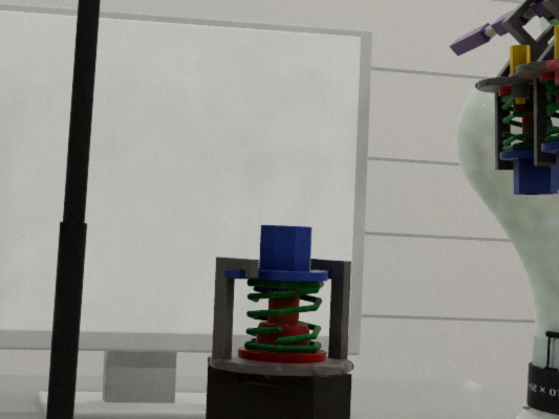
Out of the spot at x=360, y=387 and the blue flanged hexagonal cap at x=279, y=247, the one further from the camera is the spot at x=360, y=387.
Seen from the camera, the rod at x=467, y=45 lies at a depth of 0.87 metres.
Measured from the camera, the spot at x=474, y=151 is 1.10 metres away.
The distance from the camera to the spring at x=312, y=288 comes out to 0.59 metres.
